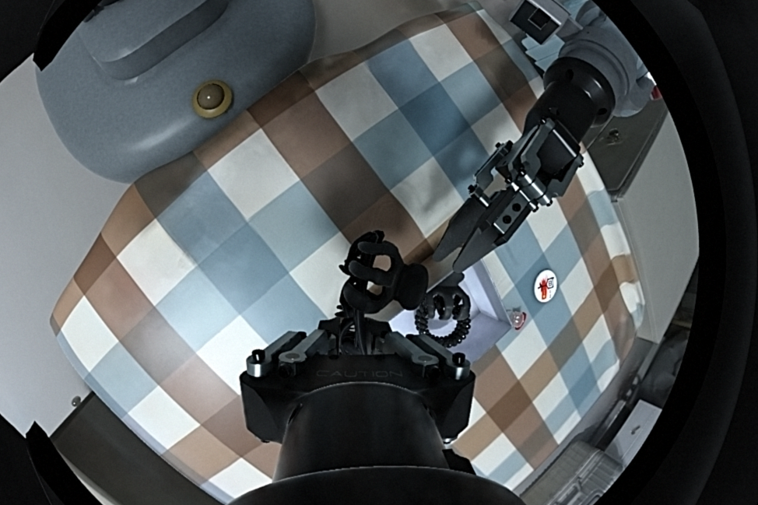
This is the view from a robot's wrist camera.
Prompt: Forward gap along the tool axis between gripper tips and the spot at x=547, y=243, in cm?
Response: 15.2 centimeters

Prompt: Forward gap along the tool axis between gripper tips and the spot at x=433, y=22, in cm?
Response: 11.3 centimeters

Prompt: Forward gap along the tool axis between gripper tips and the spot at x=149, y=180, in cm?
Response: 5.4 centimeters

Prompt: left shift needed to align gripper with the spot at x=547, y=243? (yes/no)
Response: No

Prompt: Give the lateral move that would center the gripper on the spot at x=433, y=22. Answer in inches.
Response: Right: 3.9 inches

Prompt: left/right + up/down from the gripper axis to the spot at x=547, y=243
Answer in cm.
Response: Right: 26.4 centimeters, then up: 4.6 centimeters

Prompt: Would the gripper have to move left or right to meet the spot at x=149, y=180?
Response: Left

